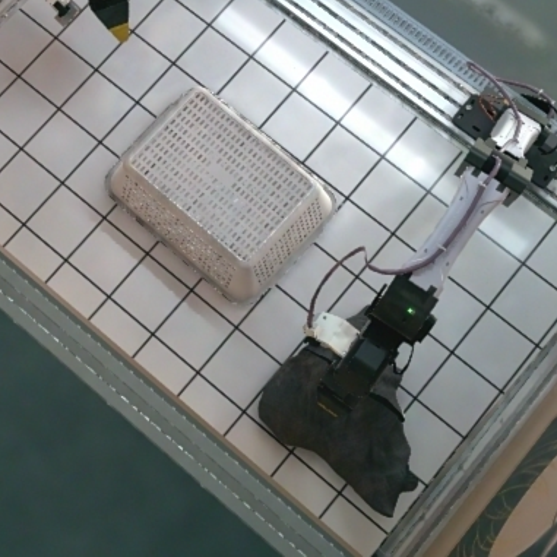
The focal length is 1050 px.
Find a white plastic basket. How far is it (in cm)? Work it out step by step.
Pixel: (241, 278)
Endpoints: (144, 129), (297, 260)
Span in pixels = sqrt((297 - 144)**2 + (260 - 129)**2) = 201 px
Actual span ~ 34.3 cm
Distance = focal length * actual span / span in pixels = 1050 * 34.3 / 201 = 179.2 cm
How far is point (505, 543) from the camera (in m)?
1.318
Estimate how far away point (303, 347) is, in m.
1.754
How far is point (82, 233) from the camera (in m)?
1.822
